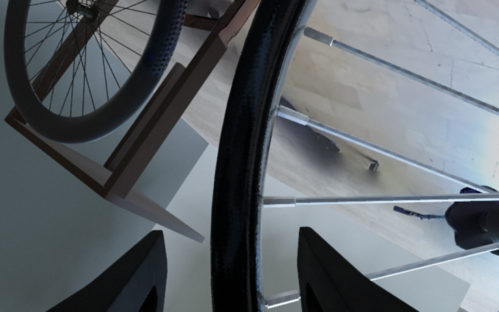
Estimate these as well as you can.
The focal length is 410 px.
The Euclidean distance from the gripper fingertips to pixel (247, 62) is 0.057 m.
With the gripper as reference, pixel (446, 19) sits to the right.
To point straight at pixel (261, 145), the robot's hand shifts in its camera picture up.
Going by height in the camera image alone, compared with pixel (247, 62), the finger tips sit lower.
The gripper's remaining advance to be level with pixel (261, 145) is 0.025 m.
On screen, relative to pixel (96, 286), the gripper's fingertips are higher.
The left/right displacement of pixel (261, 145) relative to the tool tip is 0.009 m right.
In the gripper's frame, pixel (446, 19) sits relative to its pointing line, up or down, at 0.047 m up.
